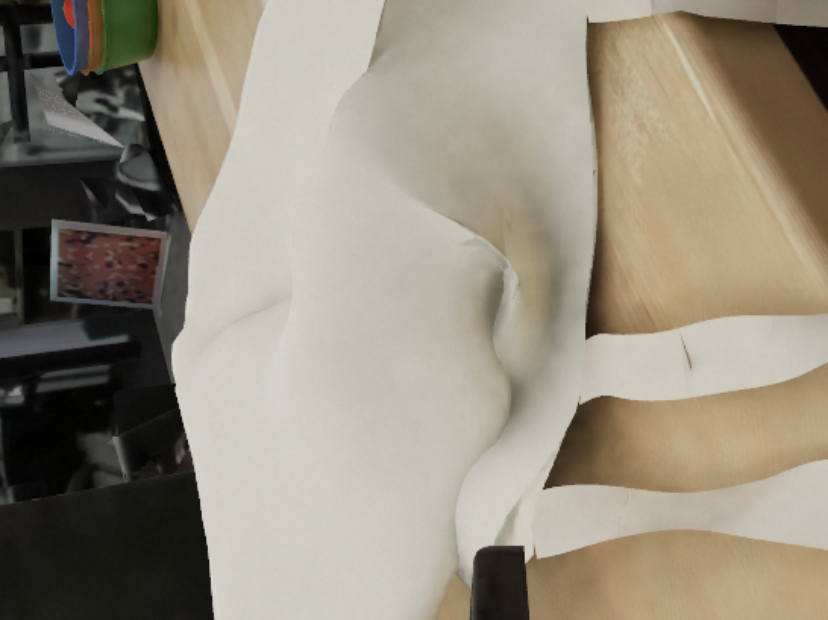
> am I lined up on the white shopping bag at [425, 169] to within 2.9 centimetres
nope
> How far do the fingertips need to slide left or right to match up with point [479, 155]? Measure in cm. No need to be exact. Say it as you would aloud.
left by four centimetres
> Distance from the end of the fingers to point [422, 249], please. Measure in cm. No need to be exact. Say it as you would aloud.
twenty-six centimetres
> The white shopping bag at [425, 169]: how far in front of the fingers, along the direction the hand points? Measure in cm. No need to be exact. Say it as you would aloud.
twenty-seven centimetres
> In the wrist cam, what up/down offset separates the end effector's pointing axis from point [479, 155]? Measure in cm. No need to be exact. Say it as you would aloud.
up by three centimetres
